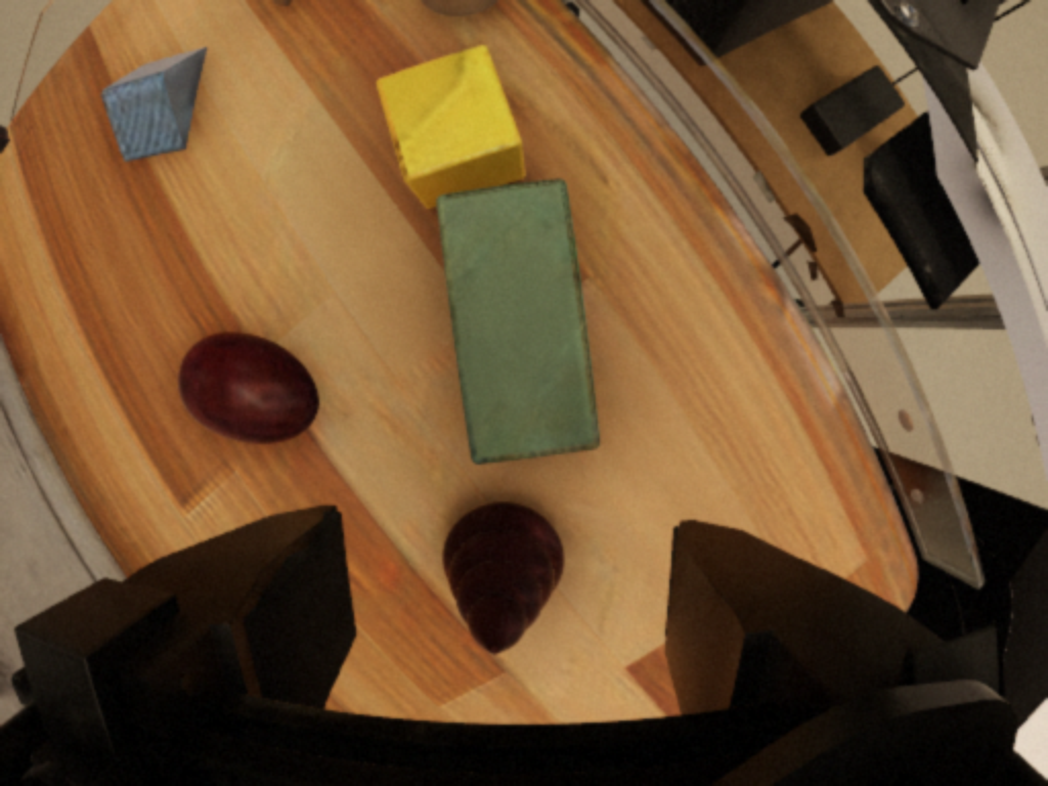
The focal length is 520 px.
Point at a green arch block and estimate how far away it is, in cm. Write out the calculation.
Position in the image: (512, 291)
Edge pixels: (500, 186), (536, 456)
Size in the image = sqrt((536 - 500)**2 + (456 - 186)**2) = 272 px
Actual size ~ 6.0 cm
Depth = focal length * actual size / size in the image = 520 * 6.0 / 272 = 11.5 cm
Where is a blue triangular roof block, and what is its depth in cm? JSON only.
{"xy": [146, 109], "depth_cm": 12.0}
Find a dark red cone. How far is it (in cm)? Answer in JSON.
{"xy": [479, 565], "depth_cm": 11.6}
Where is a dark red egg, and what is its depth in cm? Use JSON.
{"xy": [244, 400], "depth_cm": 12.9}
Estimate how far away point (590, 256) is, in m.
0.14
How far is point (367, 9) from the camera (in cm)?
13.0
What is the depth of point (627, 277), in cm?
14.0
